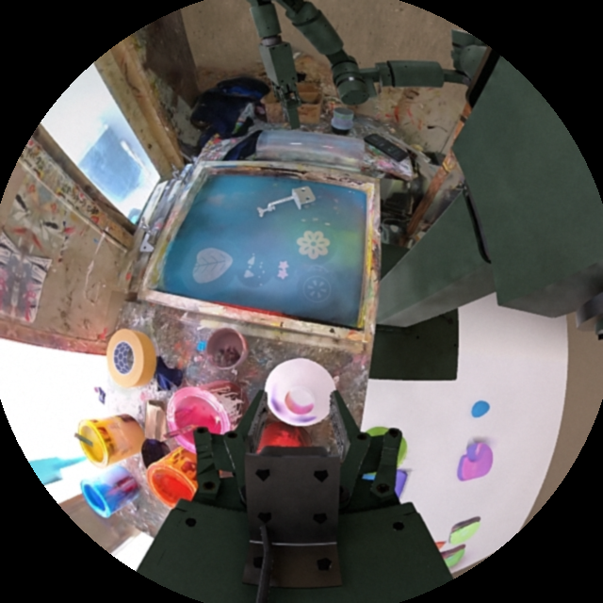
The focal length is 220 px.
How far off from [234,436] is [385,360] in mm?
715

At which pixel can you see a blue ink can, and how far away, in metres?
(122, 470), 0.322 metres

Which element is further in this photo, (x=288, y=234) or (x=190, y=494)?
(x=288, y=234)

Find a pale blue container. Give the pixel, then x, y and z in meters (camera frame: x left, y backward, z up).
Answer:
(340, 116), at (-0.131, -0.540, 0.621)

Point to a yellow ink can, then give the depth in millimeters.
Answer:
(105,449), 235 millimeters

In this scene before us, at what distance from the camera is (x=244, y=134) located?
62.6 cm

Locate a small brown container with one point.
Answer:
(226, 350)

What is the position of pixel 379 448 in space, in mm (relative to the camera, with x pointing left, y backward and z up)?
(-45, -100, -85)

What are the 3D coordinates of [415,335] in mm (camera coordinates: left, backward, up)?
(-429, -743, -130)

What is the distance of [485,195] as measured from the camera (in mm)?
196

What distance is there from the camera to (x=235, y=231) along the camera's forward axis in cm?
50.5

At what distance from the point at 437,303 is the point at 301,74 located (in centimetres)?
59.3

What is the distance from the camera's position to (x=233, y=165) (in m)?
0.53

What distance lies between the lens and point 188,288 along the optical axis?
466 millimetres

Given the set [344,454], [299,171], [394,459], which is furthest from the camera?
[299,171]

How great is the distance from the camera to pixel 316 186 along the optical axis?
0.54 meters

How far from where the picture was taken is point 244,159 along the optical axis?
0.58 m

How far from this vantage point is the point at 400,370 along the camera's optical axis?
711 mm

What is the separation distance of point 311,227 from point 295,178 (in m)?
0.18

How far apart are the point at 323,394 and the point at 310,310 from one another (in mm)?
256

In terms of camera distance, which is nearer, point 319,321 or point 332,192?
point 319,321

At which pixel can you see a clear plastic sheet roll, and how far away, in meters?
[323,143], 0.502 meters
